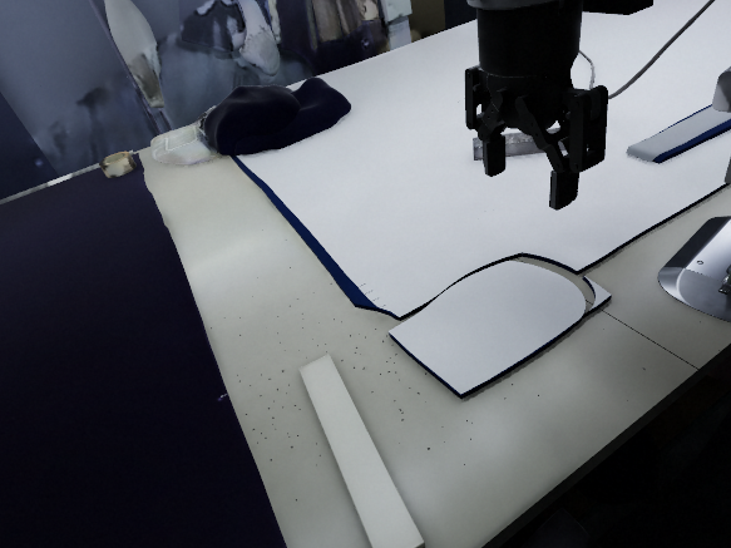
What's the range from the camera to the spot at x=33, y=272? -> 114.7 centimeters
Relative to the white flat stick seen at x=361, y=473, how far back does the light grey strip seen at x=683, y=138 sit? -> 40.1 centimeters
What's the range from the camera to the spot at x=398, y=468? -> 55.1 centimeters
